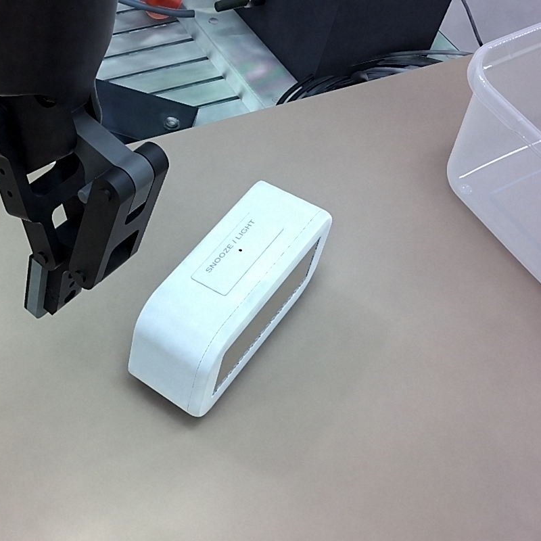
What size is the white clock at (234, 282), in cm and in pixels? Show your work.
True size ≈ 13.7 cm
Edges: (152, 388), (301, 199)
Apparent size = √((301 − 152)² + (388 − 199)²) = 241 px
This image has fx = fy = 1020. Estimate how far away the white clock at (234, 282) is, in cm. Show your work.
Distance = focal length × true size ÷ apparent size = 1020 × 13.7 ÷ 241 = 58.0 cm
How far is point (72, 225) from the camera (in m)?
0.38
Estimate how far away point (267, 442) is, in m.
0.56
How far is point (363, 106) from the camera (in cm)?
74.8
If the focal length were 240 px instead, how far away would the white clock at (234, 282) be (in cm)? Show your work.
Distance = focal length × true size ÷ apparent size = 240 × 13.7 ÷ 241 = 13.6 cm
